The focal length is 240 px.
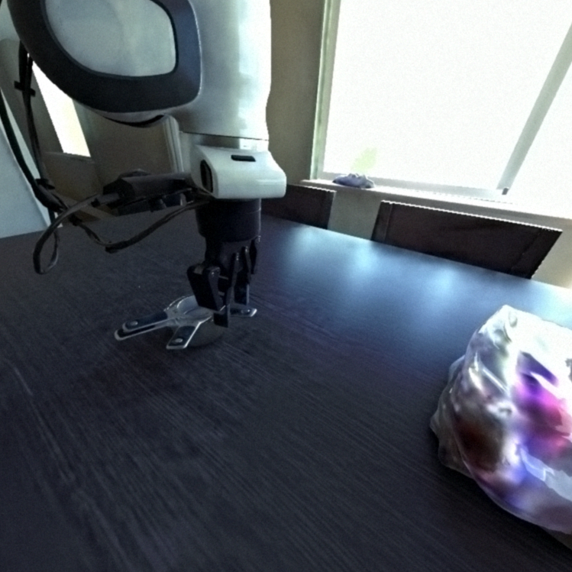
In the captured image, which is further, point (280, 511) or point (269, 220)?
point (269, 220)

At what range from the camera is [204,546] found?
19.3 centimetres

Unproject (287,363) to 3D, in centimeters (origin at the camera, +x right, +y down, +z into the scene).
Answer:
(0.3, 11.3, 35.5)

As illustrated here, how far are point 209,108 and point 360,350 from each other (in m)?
0.35

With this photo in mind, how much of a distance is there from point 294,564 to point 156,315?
1.013 feet

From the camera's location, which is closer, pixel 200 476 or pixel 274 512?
pixel 274 512

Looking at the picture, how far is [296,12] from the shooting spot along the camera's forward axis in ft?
3.63

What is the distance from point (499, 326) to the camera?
26.4 cm

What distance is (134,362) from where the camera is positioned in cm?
34.6

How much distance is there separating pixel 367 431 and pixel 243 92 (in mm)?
359

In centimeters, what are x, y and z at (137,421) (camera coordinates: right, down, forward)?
(-16.6, 15.3, 27.5)

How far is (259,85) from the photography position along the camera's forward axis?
8.37 inches

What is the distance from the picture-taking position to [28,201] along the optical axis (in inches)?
47.90

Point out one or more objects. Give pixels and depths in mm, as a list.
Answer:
- smallest metal measuring cup [188, 309]: 413 mm

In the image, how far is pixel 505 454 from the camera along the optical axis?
0.592 feet

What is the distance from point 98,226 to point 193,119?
32.44 inches

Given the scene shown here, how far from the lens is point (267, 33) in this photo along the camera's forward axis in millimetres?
204

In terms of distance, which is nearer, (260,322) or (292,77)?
(260,322)
